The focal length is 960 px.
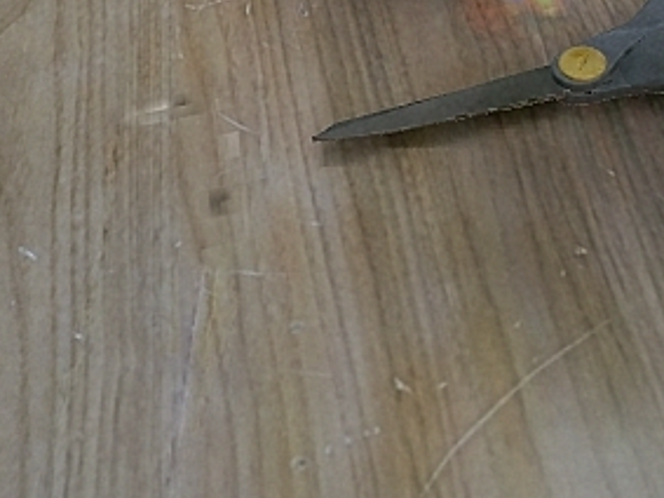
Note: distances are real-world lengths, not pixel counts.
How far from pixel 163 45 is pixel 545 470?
231 millimetres

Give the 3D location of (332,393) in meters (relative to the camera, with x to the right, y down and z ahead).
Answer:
(0.000, 0.043, 0.294)

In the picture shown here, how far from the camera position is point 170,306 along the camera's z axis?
0.321 m

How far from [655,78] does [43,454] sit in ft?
0.775

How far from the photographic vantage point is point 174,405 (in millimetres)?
301

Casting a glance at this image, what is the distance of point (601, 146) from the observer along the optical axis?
32.9 centimetres

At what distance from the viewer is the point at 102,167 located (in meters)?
0.361

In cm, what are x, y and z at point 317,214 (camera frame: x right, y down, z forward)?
(-0.5, -1.2, 33.2)

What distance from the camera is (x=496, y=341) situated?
0.966 ft

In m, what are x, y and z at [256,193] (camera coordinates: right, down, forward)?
(-0.027, -0.020, 0.342)

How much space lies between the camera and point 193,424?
29.6 centimetres

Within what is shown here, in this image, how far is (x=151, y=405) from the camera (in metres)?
0.302

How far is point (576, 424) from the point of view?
27.6 cm

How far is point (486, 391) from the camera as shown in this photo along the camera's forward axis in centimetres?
28.6
